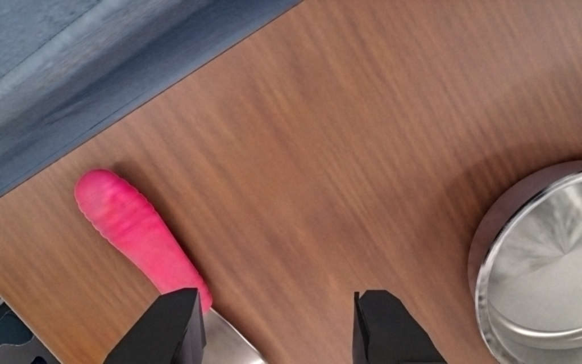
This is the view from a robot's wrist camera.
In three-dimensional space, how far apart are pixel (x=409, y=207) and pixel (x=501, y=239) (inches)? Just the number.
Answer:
1.6
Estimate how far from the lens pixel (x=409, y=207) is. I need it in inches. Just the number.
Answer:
8.5
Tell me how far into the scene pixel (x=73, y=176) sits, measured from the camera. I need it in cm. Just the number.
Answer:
20.9
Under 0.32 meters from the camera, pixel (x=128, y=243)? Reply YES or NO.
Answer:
YES
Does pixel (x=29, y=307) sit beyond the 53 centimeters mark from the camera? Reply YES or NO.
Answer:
NO
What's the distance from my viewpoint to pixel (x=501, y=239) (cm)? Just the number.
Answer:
18.8
